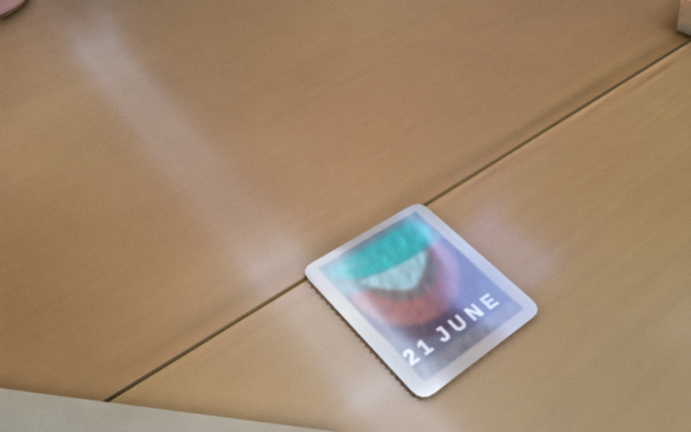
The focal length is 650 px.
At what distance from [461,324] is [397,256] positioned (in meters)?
0.04

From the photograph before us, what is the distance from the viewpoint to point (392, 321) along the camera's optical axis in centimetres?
21.4

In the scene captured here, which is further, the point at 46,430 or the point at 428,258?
the point at 428,258

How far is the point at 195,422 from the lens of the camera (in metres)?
0.19

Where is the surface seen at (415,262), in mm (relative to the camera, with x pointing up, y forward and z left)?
(-16, 230, -25)

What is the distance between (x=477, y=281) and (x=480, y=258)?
0.033ft

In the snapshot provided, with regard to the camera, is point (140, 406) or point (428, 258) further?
point (428, 258)

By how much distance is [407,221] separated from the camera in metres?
0.24

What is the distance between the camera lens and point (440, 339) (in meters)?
0.21

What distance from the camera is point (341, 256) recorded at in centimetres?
23.4

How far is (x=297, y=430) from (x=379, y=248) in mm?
73

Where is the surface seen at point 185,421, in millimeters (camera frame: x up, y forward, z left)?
(-61, 193, 48)

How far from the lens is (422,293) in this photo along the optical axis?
22.1cm

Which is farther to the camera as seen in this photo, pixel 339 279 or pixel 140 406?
pixel 339 279

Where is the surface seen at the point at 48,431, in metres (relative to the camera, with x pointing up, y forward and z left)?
(-0.064, 0.193, 0.088)

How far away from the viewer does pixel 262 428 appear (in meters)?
0.19

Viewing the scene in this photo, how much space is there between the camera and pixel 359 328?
0.700ft

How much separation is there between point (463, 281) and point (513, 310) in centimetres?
2.0

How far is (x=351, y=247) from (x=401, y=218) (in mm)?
23

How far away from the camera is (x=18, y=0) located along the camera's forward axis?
1.203 ft
